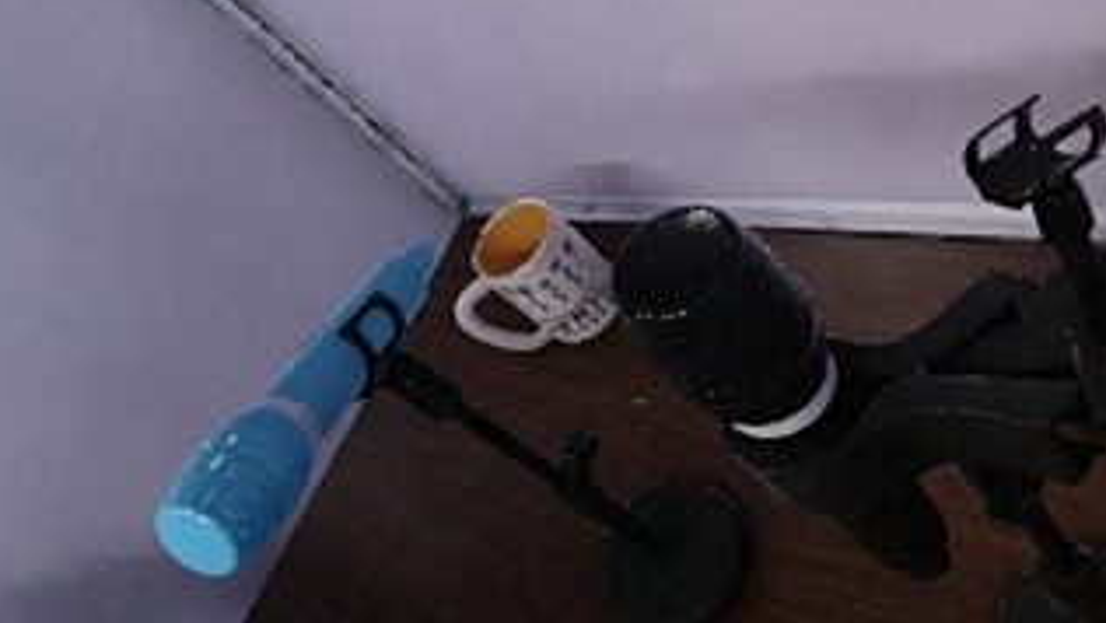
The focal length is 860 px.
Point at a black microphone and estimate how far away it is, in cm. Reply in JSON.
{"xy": [761, 362], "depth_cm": 21.9}
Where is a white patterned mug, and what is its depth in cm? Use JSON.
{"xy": [554, 285], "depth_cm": 74.7}
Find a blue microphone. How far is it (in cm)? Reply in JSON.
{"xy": [232, 470], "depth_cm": 32.5}
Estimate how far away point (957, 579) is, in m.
0.51
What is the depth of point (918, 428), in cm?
25.3
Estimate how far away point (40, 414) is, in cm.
83.3
